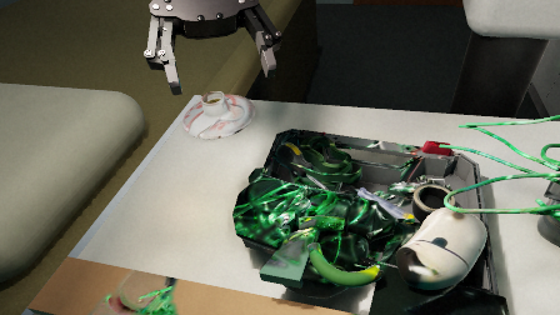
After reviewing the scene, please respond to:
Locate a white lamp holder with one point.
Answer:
[220,114]

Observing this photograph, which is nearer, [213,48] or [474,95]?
[474,95]

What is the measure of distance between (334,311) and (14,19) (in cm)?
180.3

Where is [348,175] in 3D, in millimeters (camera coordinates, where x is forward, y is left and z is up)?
(430, -91, -23)

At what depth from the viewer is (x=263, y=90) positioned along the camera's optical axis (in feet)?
3.89

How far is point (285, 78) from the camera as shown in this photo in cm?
145.6

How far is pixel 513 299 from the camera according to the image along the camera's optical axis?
34.6 cm

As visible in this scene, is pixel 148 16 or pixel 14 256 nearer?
pixel 14 256

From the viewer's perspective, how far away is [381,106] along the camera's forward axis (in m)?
1.80

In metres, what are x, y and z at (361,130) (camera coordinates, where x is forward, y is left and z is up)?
(0.569, -0.146, 0.048)

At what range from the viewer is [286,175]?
507 mm

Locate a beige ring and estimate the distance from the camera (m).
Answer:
(443, 190), 0.415 m

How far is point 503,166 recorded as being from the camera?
0.47m

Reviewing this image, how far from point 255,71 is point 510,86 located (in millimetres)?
740

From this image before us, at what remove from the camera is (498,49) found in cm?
54.3

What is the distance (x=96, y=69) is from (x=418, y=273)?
43.34 inches

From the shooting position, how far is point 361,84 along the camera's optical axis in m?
1.99

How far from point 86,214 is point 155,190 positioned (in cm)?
21.0

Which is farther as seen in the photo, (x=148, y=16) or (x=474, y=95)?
(x=148, y=16)
